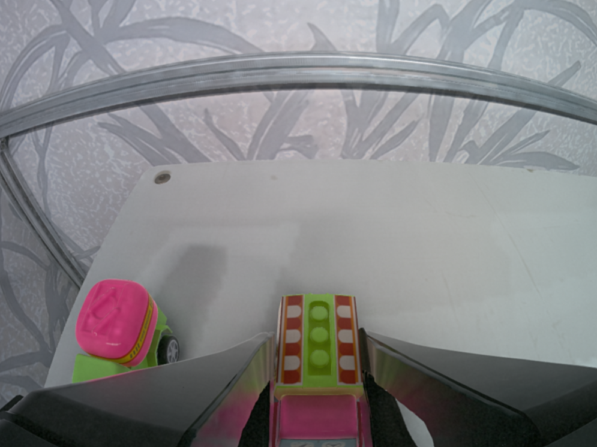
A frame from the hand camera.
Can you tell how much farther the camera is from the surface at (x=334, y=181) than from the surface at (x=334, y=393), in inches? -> 4.4 in
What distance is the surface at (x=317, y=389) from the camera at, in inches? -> 2.7 in
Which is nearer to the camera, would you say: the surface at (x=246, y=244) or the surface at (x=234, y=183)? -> the surface at (x=246, y=244)
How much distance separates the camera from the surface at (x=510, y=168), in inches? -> 7.8 in
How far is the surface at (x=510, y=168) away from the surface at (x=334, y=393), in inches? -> 8.8 in
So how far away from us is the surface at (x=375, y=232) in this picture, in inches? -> 6.0 in
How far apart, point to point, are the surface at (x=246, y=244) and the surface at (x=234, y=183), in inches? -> 2.1 in
